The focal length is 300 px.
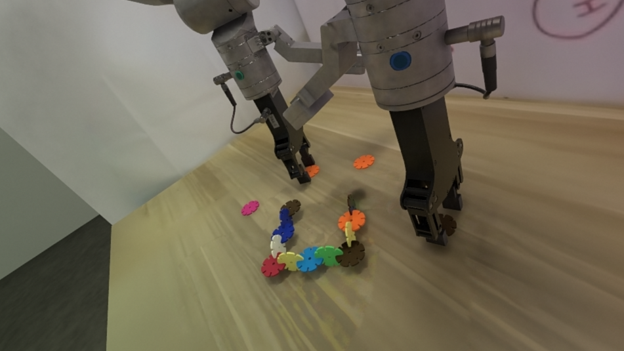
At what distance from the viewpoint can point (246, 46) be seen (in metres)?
0.360

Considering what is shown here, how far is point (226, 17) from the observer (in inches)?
13.70

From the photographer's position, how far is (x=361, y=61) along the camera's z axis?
1.143 feet

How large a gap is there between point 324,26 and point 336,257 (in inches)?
8.49

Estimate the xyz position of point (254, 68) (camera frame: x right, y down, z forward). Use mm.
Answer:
(-71, -132, 373)

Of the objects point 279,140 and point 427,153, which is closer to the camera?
point 427,153

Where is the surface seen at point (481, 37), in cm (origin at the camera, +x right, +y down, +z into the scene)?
(9.8, -7.9, 17.2)

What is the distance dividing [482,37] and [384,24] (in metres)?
0.057

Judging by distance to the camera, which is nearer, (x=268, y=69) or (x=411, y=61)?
(x=411, y=61)

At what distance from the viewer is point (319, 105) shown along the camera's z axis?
0.292m

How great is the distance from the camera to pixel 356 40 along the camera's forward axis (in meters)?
0.201

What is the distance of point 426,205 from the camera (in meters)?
0.235

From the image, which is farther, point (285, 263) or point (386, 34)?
point (285, 263)

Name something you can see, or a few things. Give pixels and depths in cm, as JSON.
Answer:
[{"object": "orange snowflake block", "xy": [358, 215], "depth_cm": 34.5}, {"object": "blue snowflake block", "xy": [307, 262], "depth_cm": 32.1}, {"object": "dark brown snowflake block", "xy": [353, 262], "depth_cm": 29.7}, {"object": "red snowflake block", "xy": [267, 264], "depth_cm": 34.4}]

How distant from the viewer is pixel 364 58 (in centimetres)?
20.4

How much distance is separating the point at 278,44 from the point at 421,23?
0.738ft

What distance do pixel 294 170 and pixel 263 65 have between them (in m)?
0.150

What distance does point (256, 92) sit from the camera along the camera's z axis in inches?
15.24
